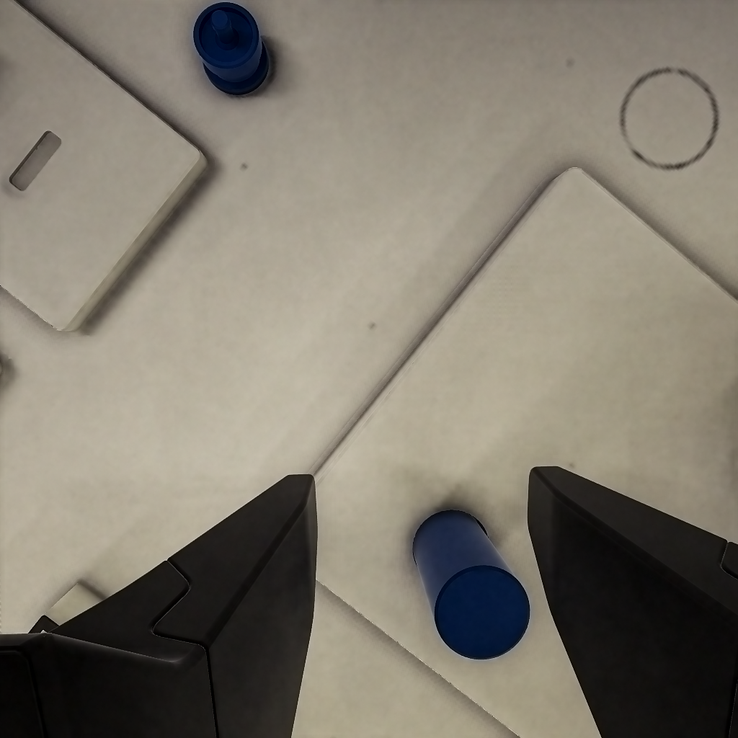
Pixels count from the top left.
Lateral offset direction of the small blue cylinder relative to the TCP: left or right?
left
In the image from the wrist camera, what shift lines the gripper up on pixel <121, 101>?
left by 6.1 cm, up by 6.3 cm
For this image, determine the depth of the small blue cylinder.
14.0 cm
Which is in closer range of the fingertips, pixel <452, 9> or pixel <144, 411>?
pixel <144, 411>
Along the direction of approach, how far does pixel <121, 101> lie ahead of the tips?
6.4 cm
